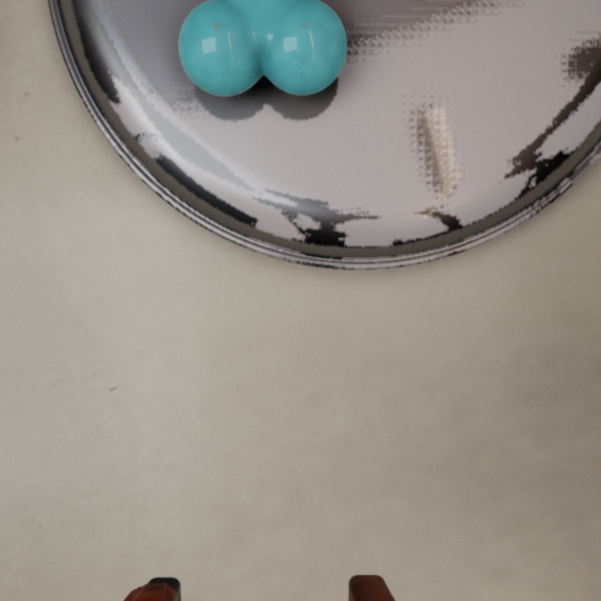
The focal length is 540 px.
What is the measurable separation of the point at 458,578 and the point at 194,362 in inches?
5.93

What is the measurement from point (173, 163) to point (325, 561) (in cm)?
18.1

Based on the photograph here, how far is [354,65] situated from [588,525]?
0.716ft

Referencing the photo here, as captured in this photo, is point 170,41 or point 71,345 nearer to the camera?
point 170,41

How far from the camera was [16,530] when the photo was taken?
0.753 feet

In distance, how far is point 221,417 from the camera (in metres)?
0.230

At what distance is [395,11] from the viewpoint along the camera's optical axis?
0.206m

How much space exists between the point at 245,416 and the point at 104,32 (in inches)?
6.41

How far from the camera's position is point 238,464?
0.231 metres

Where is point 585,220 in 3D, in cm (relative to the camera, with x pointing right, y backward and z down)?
(12.0, -23.1, -3.4)

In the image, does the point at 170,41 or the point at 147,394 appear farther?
the point at 147,394

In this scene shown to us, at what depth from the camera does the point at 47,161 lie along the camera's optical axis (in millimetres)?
224

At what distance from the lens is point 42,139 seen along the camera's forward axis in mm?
223

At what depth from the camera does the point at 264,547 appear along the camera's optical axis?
233 mm

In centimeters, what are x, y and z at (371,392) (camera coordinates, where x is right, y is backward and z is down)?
(3.0, -23.2, 4.0)

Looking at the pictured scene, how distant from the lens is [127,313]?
0.227 m

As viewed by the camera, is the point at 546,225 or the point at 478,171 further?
the point at 546,225
